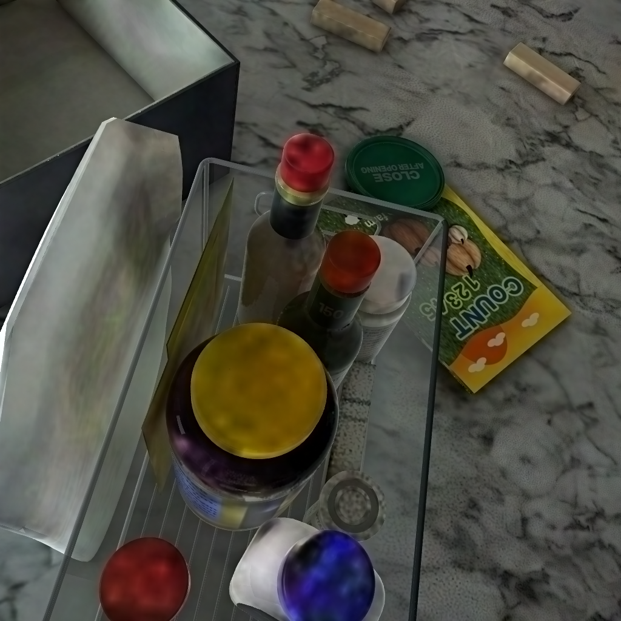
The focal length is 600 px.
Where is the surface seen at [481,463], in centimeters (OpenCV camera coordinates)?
(12.1, 10.8, 42.1)

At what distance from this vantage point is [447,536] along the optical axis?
1.295 feet

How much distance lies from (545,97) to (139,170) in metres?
0.51

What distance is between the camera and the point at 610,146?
0.59 m

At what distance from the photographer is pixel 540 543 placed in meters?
0.40

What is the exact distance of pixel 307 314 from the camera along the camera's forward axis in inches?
11.93

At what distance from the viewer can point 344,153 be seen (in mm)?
527

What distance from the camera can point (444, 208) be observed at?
1.675ft

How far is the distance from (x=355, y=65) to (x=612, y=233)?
287 mm

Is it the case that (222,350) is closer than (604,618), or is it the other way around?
(222,350)

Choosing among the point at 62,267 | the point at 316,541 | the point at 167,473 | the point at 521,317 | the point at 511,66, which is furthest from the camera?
the point at 511,66

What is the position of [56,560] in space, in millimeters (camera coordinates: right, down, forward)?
(-149, 146, 349)

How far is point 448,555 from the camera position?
1.277 feet

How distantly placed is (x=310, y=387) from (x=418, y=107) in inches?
15.93

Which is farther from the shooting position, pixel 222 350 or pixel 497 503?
pixel 497 503

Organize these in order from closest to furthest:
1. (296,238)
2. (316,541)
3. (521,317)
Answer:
(316,541) → (296,238) → (521,317)

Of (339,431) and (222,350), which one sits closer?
(222,350)

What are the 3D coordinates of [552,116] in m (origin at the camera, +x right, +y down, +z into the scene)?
(0.242, -0.193, 0.596)

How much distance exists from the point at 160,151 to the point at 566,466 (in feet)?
1.17

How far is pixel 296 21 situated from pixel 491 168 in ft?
0.80

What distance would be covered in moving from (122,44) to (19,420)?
419 millimetres

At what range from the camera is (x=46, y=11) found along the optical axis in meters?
0.54

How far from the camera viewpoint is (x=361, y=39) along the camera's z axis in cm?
58.7
